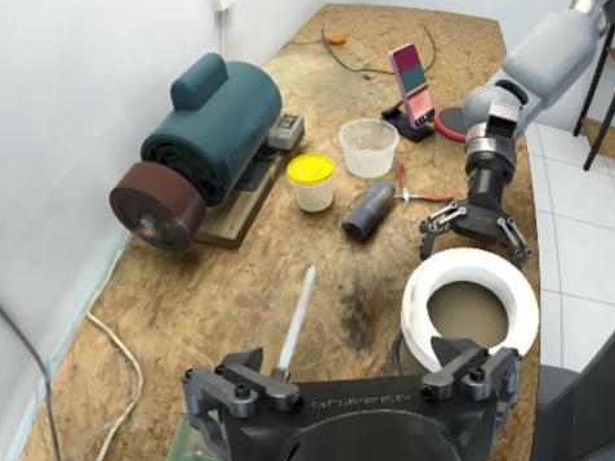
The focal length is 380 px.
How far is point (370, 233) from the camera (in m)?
0.61
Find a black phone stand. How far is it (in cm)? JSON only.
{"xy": [401, 119], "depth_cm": 77.0}
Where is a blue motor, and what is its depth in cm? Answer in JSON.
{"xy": [209, 112], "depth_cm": 53.1}
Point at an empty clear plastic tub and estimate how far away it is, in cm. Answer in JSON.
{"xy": [357, 135], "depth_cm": 69.9}
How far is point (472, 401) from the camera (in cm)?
11.2
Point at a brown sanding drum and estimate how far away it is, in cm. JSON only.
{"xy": [166, 218], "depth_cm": 49.8}
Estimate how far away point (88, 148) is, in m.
0.50
